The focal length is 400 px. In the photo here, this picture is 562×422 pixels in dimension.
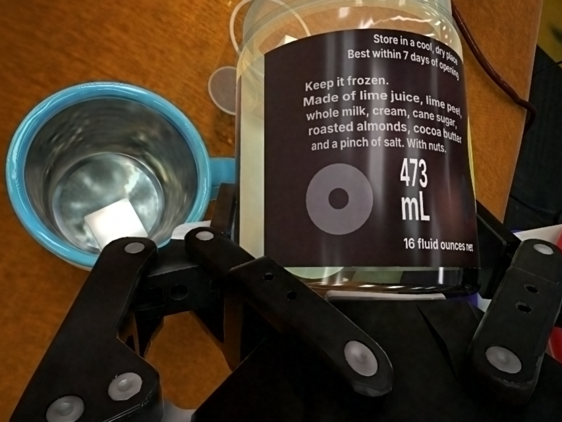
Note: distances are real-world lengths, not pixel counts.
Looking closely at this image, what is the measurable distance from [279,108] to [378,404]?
0.085 m

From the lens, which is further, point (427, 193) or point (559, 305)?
point (427, 193)

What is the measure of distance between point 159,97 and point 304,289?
131 millimetres

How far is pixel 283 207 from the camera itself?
0.382 ft

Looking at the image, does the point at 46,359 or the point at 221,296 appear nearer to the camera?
the point at 46,359

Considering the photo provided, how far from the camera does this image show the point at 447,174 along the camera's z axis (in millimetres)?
117

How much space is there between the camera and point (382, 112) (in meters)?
0.113

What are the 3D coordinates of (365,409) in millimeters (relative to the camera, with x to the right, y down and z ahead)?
(14, 33, 68)

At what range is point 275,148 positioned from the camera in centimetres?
12.1

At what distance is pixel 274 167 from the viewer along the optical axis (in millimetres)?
120

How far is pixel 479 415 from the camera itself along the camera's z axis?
0.070m

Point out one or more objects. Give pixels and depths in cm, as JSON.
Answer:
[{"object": "dark brown lamp cord", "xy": [510, 91], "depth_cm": 43.1}]

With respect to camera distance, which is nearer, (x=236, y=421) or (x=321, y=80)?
(x=236, y=421)

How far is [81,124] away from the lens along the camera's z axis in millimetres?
193

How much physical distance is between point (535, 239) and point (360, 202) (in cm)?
5.6

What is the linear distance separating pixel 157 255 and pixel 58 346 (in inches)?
1.41

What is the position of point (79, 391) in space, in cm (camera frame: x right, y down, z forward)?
(-3.5, 3.1, 6.8)

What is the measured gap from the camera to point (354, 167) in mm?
111
